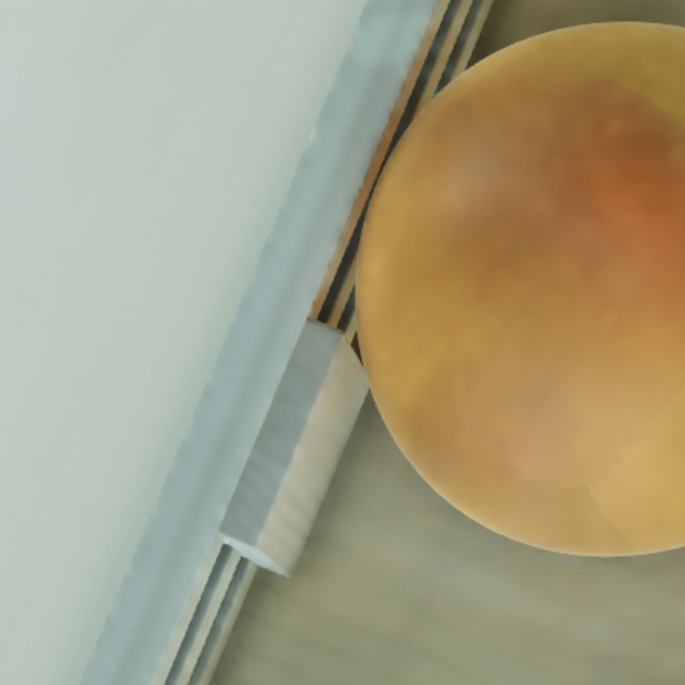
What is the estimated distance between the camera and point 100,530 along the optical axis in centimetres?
53.2

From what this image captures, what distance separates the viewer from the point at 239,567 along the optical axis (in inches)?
20.21

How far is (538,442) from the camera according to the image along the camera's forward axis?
1.507 ft

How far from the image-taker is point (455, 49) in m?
0.521

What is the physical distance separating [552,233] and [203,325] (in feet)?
0.311

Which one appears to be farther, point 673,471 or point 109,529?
point 109,529

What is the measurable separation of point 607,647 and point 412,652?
0.091 feet

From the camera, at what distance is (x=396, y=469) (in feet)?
1.718

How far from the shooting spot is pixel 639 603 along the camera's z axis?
518 mm

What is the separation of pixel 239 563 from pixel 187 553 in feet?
0.132

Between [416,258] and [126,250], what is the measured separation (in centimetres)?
8.5

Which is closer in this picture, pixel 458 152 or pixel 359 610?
pixel 458 152

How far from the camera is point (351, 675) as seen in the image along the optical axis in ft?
1.706

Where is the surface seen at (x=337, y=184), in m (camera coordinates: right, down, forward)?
(-0.001, -0.021, 0.479)

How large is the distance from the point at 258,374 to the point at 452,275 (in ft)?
0.110

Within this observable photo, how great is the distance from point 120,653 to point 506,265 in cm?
7.3

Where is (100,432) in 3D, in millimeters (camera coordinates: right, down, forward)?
(-36, 13, 534)

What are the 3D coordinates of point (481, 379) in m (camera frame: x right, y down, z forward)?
(0.018, 0.005, 0.458)

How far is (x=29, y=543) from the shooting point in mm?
532

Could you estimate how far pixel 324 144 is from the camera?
48.0 cm

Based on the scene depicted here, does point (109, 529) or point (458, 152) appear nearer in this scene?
point (458, 152)
